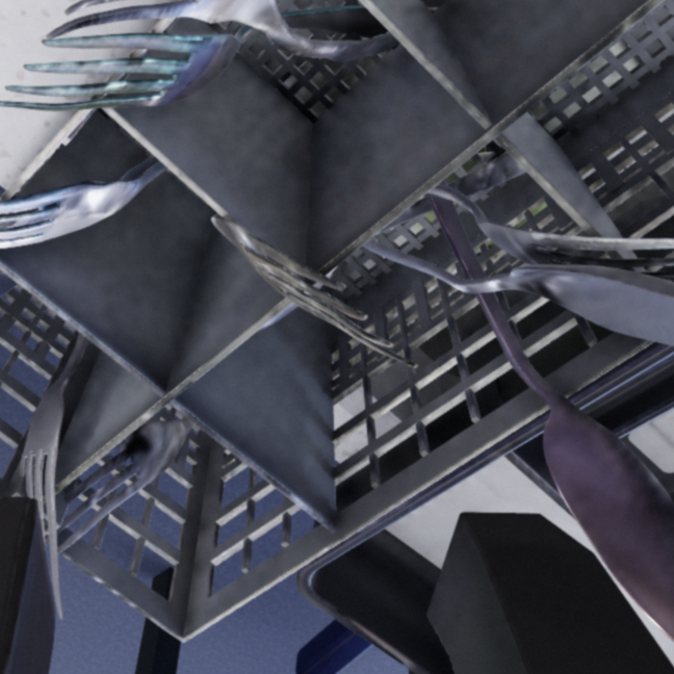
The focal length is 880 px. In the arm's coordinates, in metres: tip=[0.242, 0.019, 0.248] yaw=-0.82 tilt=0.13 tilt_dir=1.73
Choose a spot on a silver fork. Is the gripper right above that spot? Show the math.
Silver fork: pixel (80, 211)
Going straight down, the gripper lands at: (292, 35)
Gap right in the image ~ -0.052 m
Gap up in the image ~ -0.016 m
Image right, in the arm's axes = (cos(yaw), sin(yaw)) = (cos(-0.82), sin(-0.82)) = (0.682, -0.731)
Image up, in the arm's axes = (-sin(yaw), cos(yaw)) = (0.731, 0.682)
Move = gap right * image right + gap up * image up = -0.052 * (0.682, -0.731) + (-0.016) * (0.731, 0.682) = (-0.047, 0.027) m
New position = tip + move = (0.242, 0.019) + (-0.047, 0.027) = (0.195, 0.046) m
Distance to move = sqrt((-0.047)**2 + 0.027**2) = 0.054 m
Lined up (within 0.02 m)? 0.054 >= 0.02, so no
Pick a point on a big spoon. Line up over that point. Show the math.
Big spoon: pixel (597, 463)
Going straight down, the gripper lands at: (292, 35)
Gap right in the image ~ 0.075 m
Gap up in the image ~ -0.050 m
Image right, in the arm's axes = (cos(yaw), sin(yaw)) = (cos(-0.82), sin(-0.82)) = (0.682, -0.731)
Image up, in the arm's axes = (-sin(yaw), cos(yaw)) = (0.731, 0.682)
Move = gap right * image right + gap up * image up = 0.075 * (0.682, -0.731) + (-0.050) * (0.731, 0.682) = (0.015, -0.089) m
New position = tip + move = (0.242, 0.019) + (0.015, -0.089) = (0.257, -0.070) m
Distance to move = sqrt(0.015**2 + (-0.089)**2) = 0.090 m
Lined up before moving (within 0.02 m)? 0.090 >= 0.02, so no
